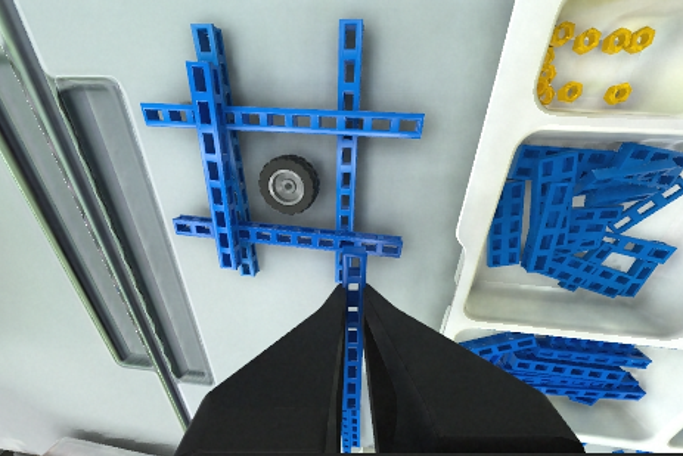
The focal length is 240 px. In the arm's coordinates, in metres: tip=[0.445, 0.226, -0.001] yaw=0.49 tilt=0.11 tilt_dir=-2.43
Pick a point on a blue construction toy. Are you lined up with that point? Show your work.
Blue construction toy: pixel (570, 267)
Spot straight below the gripper: (357, 252)
Error right in the picture ≈ 0.115 m
Error up in the picture ≈ 0.001 m
Picture right, in the arm's axes = (cos(yaw), sin(yaw)) = (cos(0.49), sin(0.49)) = (0.882, 0.471)
Picture up, in the arm's axes = (-sin(yaw), cos(yaw)) = (-0.471, 0.882)
Move = error right × picture right + error up × picture up = 0.115 × (0.882, 0.471) + 0.001 × (-0.471, 0.882) = (0.101, 0.055) m
Target = tip + move = (0.445, 0.226) + (0.101, 0.055) = (0.546, 0.281) m
Distance to move = √(0.101² + 0.055²) = 0.115 m
Lined up (within 0.02 m)? 0.115 ≥ 0.02, so no
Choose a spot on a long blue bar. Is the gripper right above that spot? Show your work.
Long blue bar: pixel (220, 171)
Spot straight below the gripper: (357, 252)
Error right in the picture ≈ -0.064 m
Error up in the picture ≈ 0.051 m
Picture right, in the arm's axes = (cos(yaw), sin(yaw)) = (cos(0.49), sin(0.49)) = (0.882, 0.471)
Picture up, in the arm's axes = (-sin(yaw), cos(yaw)) = (-0.471, 0.882)
Move = error right × picture right + error up × picture up = -0.064 × (0.882, 0.471) + 0.051 × (-0.471, 0.882) = (-0.080, 0.015) m
Target = tip + move = (0.445, 0.226) + (-0.080, 0.015) = (0.365, 0.241) m
Distance to move = √((-0.080)² + 0.015²) = 0.081 m
Lined up (within 0.02 m)? 0.081 ≥ 0.02, so no
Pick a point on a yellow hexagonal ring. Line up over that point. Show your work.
Yellow hexagonal ring: pixel (623, 92)
Spot straight below the gripper: (357, 252)
Error right in the picture ≈ 0.106 m
Error up in the picture ≈ 0.084 m
Picture right, in the arm's axes = (cos(yaw), sin(yaw)) = (cos(0.49), sin(0.49)) = (0.882, 0.471)
Picture up, in the arm's axes = (-sin(yaw), cos(yaw)) = (-0.471, 0.882)
Move = error right × picture right + error up × picture up = 0.106 × (0.882, 0.471) + 0.084 × (-0.471, 0.882) = (0.054, 0.124) m
Target = tip + move = (0.445, 0.226) + (0.054, 0.124) = (0.499, 0.350) m
Distance to move = √(0.054² + 0.124²) = 0.135 m
Lined up before the move (within 0.02 m)? 0.135 ≥ 0.02, so no
